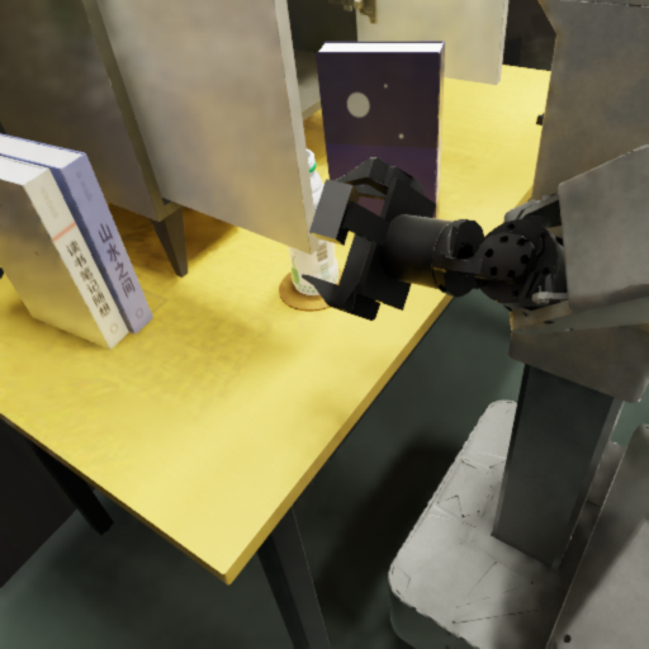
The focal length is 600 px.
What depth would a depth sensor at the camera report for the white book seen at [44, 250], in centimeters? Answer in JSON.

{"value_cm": 69.8}

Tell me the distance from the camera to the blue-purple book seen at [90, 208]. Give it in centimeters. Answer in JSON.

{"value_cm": 69.1}

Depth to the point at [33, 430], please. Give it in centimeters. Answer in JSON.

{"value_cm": 71.2}

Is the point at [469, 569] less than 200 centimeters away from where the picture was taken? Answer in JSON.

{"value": true}

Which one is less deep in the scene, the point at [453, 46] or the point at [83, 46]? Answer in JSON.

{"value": "point at [83, 46]"}

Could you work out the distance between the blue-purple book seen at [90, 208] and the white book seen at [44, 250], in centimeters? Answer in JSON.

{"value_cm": 7.4}

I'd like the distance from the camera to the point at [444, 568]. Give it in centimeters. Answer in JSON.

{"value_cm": 105.4}

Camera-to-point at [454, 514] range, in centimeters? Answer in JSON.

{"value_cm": 112.8}

